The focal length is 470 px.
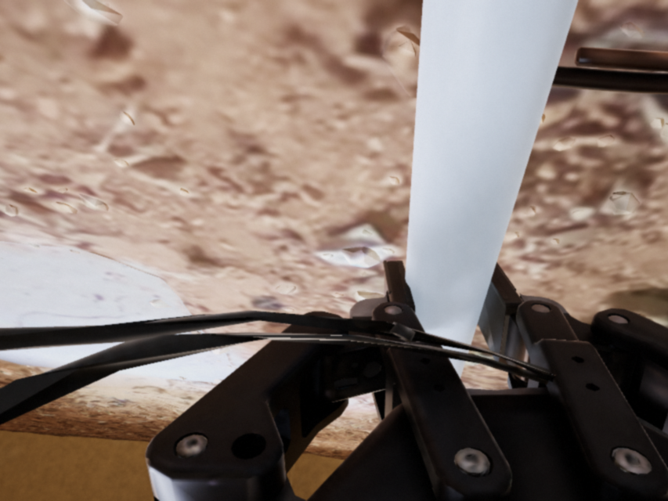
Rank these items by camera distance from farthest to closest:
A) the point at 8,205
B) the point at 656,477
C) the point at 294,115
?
the point at 8,205 > the point at 294,115 > the point at 656,477

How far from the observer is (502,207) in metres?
0.108

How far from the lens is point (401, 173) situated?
13.36 inches

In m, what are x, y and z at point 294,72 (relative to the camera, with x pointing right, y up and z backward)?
(-0.023, 0.105, -0.276)

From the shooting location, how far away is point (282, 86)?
28.6cm

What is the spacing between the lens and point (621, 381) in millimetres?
118

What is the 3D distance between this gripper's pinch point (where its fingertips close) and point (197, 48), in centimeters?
19.7

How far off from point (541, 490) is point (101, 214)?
1.464 feet

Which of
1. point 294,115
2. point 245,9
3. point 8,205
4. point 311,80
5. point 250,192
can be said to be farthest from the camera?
point 8,205

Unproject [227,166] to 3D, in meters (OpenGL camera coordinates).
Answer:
(-0.080, 0.063, -0.355)

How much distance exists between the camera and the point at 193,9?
248 millimetres

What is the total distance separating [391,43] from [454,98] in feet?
0.576

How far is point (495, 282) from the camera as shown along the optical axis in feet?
0.479

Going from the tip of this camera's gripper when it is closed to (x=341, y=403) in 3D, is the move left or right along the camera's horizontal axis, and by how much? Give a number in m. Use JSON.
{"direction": "left", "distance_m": 0.036}

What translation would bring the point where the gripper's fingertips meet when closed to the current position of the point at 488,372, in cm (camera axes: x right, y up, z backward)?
(16.1, -14.5, -41.9)

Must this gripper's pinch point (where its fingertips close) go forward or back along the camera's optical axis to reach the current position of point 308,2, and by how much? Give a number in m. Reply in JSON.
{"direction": "forward", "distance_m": 0.067}

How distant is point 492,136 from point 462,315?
6.9 centimetres

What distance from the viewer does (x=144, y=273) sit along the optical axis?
55.8 cm

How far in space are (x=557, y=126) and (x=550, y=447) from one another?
0.249 metres

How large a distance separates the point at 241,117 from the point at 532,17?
10.22 inches

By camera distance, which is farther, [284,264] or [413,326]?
[284,264]

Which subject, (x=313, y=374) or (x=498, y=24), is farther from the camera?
(x=313, y=374)

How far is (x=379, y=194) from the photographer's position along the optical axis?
357 millimetres

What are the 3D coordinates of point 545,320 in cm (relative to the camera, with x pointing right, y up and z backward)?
(5.5, -1.8, -11.8)

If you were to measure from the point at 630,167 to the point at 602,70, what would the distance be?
10.2 cm

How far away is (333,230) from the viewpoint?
40.3 cm
